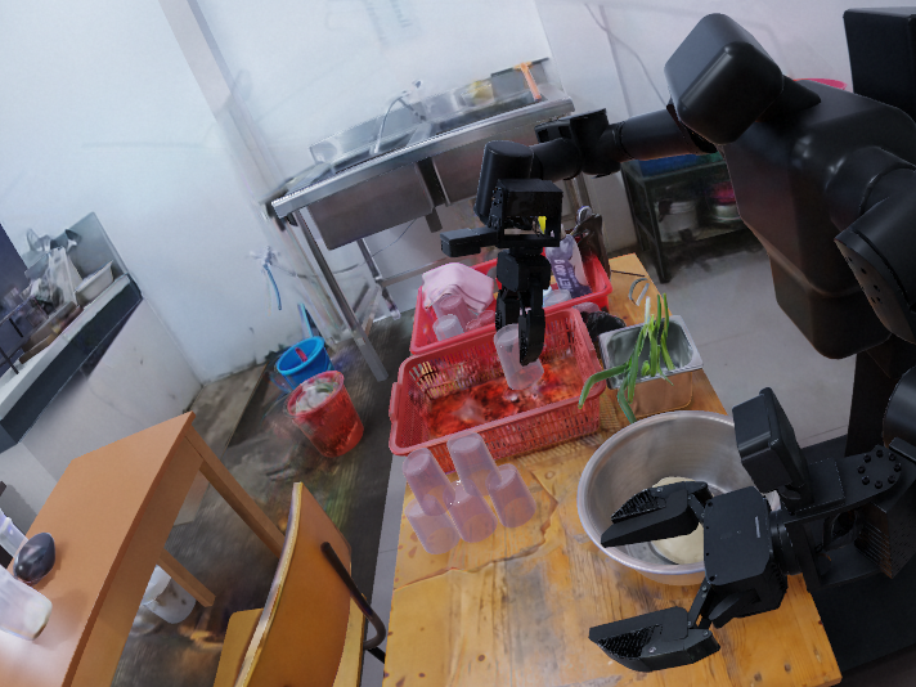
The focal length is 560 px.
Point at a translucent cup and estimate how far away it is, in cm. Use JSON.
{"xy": [511, 367], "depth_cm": 86.9}
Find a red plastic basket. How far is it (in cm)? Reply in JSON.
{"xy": [506, 414], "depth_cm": 108.9}
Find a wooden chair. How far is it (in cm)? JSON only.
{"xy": [315, 600], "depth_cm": 71.1}
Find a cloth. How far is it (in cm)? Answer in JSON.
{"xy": [475, 283], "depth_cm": 132.2}
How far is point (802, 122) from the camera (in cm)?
44.1
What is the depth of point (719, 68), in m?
0.415
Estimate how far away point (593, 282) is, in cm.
124.7
